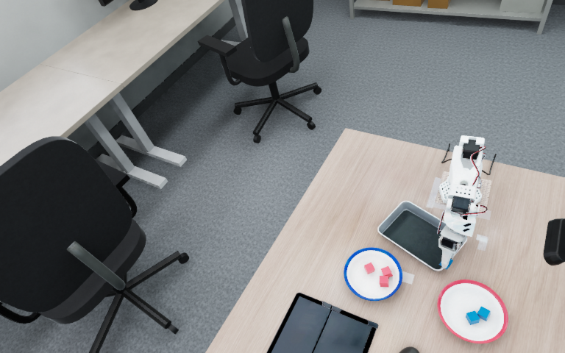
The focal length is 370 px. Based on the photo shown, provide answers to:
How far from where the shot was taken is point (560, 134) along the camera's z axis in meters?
2.038

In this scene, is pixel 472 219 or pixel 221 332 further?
pixel 221 332

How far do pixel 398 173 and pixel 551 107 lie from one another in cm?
161.2

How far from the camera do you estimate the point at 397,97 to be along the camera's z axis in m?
2.493

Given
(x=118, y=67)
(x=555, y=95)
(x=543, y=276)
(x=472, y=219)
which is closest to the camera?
(x=472, y=219)

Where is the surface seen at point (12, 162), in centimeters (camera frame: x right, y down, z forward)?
(-69.5, -3.5, 96.7)

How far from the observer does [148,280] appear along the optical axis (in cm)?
196.7

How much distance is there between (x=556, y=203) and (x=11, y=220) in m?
1.464

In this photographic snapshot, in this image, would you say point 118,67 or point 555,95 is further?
point 555,95

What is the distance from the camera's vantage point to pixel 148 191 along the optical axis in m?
2.394

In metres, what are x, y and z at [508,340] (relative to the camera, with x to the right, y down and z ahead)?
(0.491, 0.355, 0.813)

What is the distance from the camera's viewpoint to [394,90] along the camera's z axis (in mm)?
2546

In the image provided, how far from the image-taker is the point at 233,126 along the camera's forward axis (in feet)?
8.661

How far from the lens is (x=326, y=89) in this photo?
2.702 meters

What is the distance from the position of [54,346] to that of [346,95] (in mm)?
2236

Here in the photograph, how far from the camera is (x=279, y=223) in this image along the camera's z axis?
2032 mm

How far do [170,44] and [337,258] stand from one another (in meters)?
1.620

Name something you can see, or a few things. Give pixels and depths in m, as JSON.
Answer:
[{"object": "grey tray", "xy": [382, 228], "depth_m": 1.035}, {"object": "blue rimmed white dish", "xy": [357, 282], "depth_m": 0.957}, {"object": "red rimmed white dish", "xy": [452, 310], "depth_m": 0.869}]
